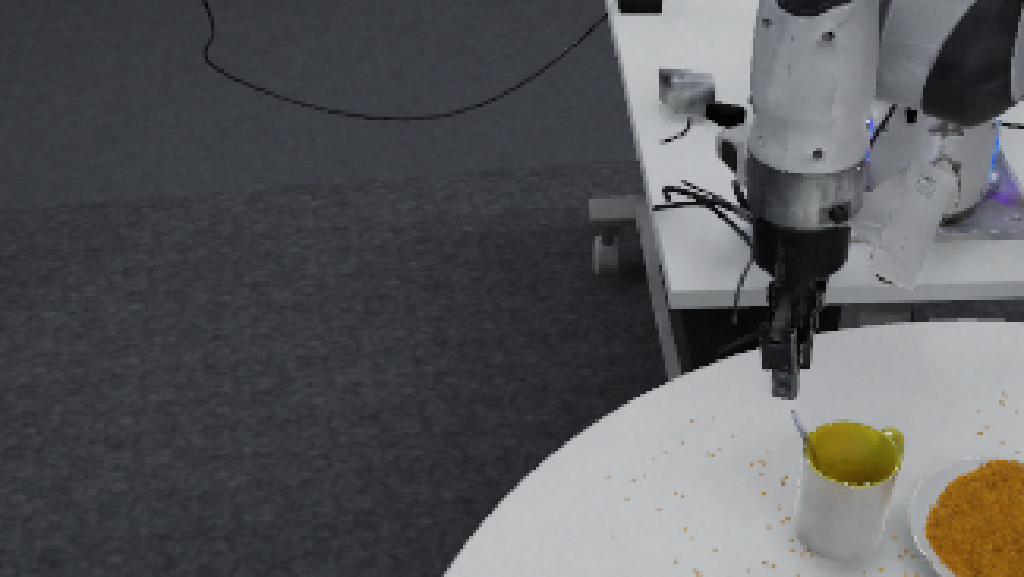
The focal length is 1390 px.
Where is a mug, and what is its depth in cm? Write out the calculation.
Position in the image: (855, 480)
Endpoints: (835, 560), (858, 422)
Span in pixels = sqrt((858 - 835)**2 + (560 - 422)**2) = 140 px
True span ~ 12.2 cm
Distance = focal length * true span / span in pixels = 1390 * 12.2 / 140 = 121.1 cm
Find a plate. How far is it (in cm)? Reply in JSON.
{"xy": [924, 499], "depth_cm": 126.6}
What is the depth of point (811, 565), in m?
1.220
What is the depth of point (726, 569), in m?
1.214
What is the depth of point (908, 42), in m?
0.973
